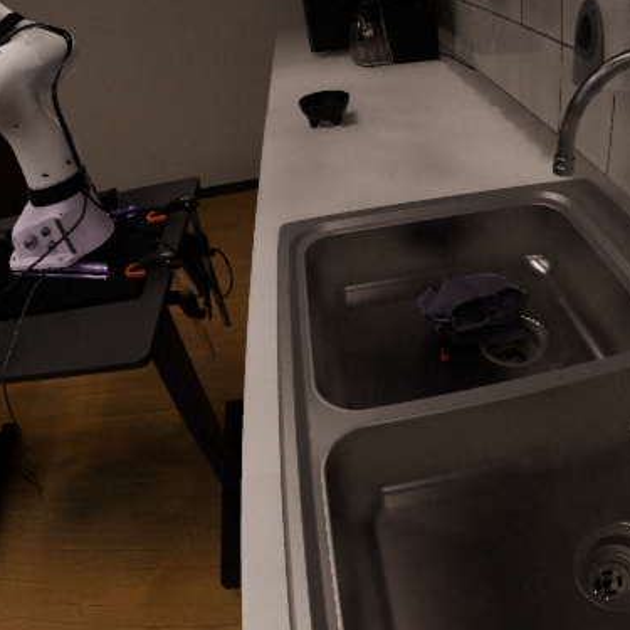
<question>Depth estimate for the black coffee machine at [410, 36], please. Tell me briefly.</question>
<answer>The distance from the camera to the black coffee machine at [410, 36] is 149.9 cm.</answer>
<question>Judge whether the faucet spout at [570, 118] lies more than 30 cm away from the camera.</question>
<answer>Yes</answer>
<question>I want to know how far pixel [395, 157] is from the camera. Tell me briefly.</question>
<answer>In camera coordinates, pixel [395, 157] has a depth of 101.3 cm.</answer>
